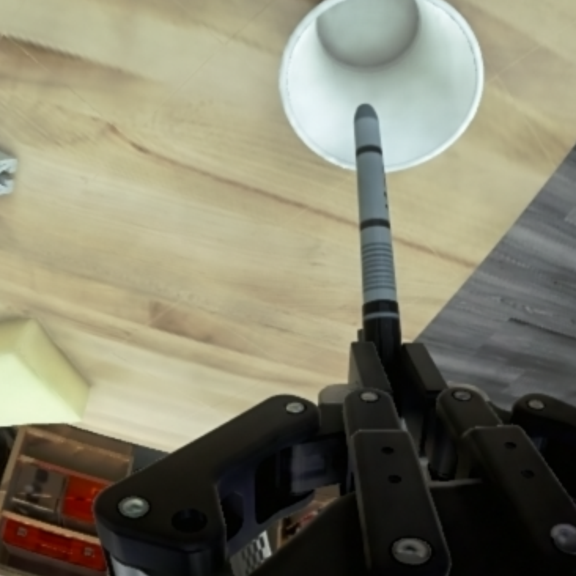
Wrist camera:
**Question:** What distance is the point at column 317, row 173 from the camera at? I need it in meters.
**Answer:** 0.361 meters

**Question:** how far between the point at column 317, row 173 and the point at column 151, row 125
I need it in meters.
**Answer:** 0.122 meters

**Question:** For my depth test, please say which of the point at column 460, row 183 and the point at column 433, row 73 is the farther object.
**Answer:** the point at column 460, row 183

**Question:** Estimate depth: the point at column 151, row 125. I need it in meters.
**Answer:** 0.336 meters

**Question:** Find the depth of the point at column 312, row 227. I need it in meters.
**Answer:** 0.397 meters

